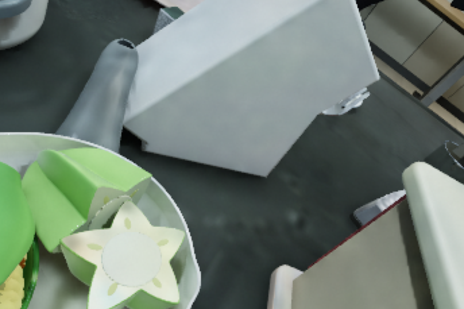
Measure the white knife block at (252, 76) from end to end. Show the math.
Actual span ≈ 14.2 cm
Endpoints: (143, 151), (356, 5)
Span in the image = sqrt((356 - 143)^2 + (151 - 5)^2) = 258 px
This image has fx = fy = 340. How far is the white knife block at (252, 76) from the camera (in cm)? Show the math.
Distance from the camera = focal length * actual span / span in the image = 340 * 14.2 / 258 = 18.7 cm
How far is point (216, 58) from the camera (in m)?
0.171
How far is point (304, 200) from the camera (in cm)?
26.1
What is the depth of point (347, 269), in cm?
15.3
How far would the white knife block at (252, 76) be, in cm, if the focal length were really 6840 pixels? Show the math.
Distance from the camera = focal length * actual span / span in the image = 6840 * 14.2 / 258 = 376.5 cm
